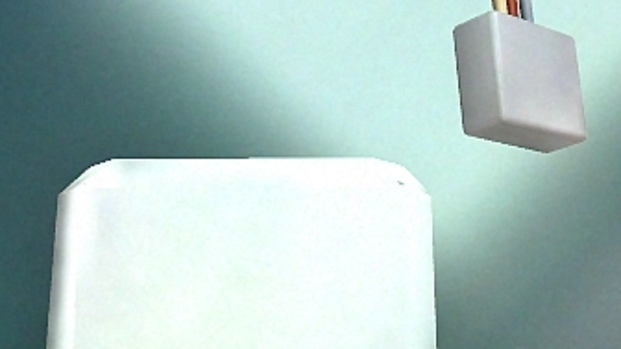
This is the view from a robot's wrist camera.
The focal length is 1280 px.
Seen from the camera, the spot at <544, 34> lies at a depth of 0.07 meters.
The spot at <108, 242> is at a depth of 0.10 meters.
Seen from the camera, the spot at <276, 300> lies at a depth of 0.10 meters.
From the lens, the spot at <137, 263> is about 0.10 meters away.
